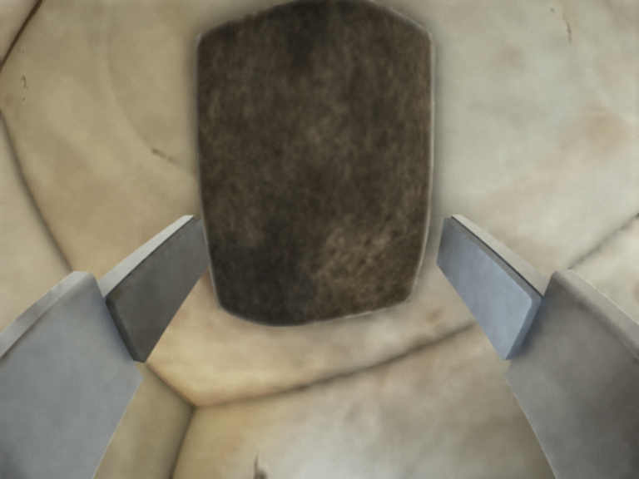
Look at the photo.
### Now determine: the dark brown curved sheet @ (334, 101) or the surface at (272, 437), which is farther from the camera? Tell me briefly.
The farther one is the surface at (272, 437).

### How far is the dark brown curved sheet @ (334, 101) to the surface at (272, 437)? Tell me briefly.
It comes to 0.176 m.

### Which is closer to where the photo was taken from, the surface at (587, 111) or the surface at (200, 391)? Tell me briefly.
The surface at (587, 111) sits closer.

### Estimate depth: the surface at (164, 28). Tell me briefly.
I'd estimate 0.086 m.

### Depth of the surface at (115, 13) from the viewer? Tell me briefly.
Its depth is about 0.079 m.

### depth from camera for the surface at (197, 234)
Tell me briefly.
That's 0.083 m.

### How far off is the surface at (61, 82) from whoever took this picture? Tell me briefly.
Estimated at 0.091 m.

